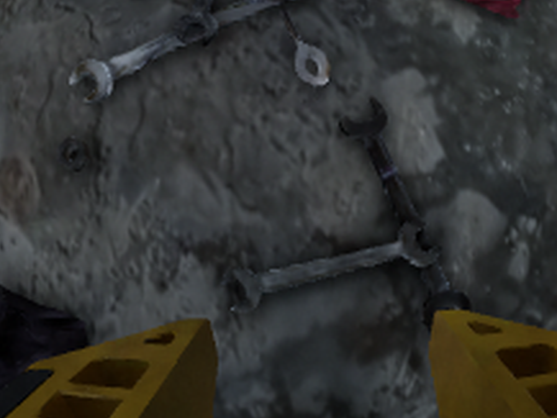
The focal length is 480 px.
[INFO] 3D distance between the surface at [247, 83] and the dark wrench near [394, 193] (cm): 11.2
[INFO] the surface at [55, 214] camera depth (cm): 27.2
[INFO] camera range to the surface at [278, 88] (cm): 28.9
[INFO] the dark wrench near [394, 193] camera distance (cm): 27.9
[INFO] the long grey combination wrench near [116, 70] distance from the surface at [463, 396] (cm): 27.4
[INFO] distance camera to the long grey combination wrench near [116, 70] (cm): 28.2
[INFO] the surface at [345, 160] / the surface at [396, 316] distance (cm): 10.0
[INFO] range to the surface at [247, 83] (cm): 29.0
